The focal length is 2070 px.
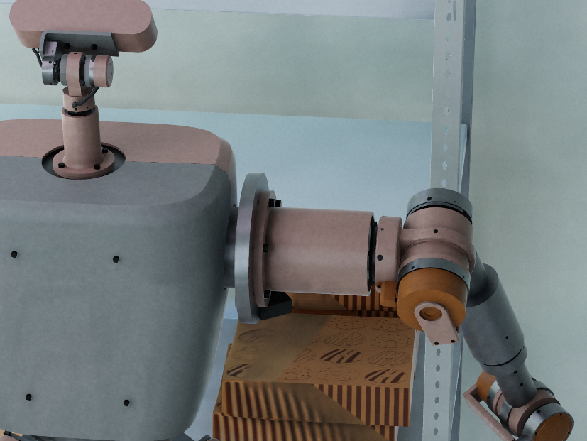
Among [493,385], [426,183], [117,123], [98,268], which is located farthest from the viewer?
[426,183]

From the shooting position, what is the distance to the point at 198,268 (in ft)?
7.201

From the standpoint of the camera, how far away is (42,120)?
234.4 centimetres

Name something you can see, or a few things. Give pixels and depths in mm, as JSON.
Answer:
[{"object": "brown cardboard box", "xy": [376, 390], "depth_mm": 2856}]

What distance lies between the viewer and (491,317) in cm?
237.7

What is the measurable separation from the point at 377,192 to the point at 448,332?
2.141 feet

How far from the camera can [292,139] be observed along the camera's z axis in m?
3.009

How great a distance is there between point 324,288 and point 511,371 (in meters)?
0.320

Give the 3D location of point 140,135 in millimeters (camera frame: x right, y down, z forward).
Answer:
(-171, -94, 2304)

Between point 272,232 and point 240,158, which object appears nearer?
point 272,232

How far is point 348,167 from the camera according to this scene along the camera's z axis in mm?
2929

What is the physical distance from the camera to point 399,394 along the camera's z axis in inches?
112.42

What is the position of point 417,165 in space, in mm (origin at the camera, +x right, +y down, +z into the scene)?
(175, -79, 2931)

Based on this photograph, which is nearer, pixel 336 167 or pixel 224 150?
pixel 224 150

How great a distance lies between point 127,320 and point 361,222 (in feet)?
0.899

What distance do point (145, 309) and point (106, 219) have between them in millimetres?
115

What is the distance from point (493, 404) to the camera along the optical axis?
255.4 cm

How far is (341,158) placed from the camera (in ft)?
9.693
